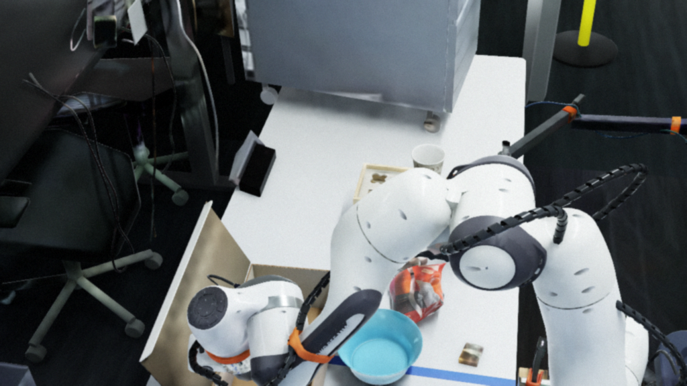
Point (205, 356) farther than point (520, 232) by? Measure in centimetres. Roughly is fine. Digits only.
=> 33
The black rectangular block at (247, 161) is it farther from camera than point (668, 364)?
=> Yes
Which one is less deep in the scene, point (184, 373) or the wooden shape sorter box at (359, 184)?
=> point (184, 373)
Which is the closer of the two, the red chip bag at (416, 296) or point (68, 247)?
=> red chip bag at (416, 296)
